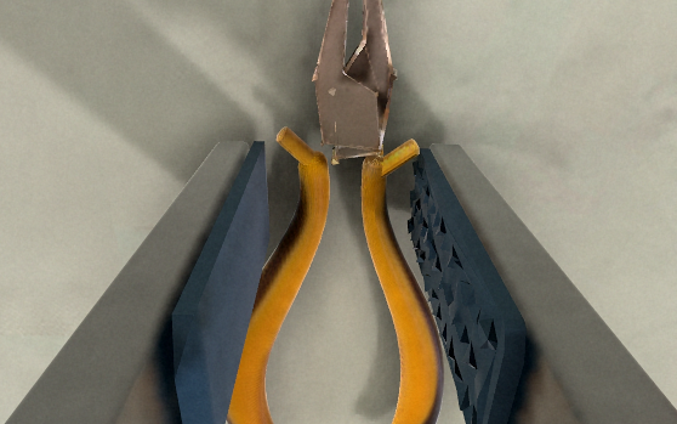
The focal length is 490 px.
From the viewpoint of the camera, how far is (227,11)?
0.087 metres

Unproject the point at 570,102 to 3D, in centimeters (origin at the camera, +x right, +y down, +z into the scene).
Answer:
(4.4, -2.1, 9.4)

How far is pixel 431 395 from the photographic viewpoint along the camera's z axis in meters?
0.109

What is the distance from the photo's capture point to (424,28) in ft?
0.290

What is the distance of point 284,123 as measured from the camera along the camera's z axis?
0.096 m

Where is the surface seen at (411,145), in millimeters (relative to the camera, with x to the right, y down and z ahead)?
(13, -11, 85)

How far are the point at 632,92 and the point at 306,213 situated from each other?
0.065 m

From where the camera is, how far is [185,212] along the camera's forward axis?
64 mm

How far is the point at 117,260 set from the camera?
0.109 metres

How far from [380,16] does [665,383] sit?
11.6cm

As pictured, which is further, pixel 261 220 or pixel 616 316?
pixel 616 316

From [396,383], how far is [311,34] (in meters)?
0.086

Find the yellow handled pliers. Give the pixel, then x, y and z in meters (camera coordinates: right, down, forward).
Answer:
[345,96], at (0.001, -0.019, 0.083)

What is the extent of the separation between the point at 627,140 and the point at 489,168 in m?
0.027

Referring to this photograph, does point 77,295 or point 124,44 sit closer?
point 124,44

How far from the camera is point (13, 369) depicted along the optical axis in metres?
0.123

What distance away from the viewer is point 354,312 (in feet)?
0.378
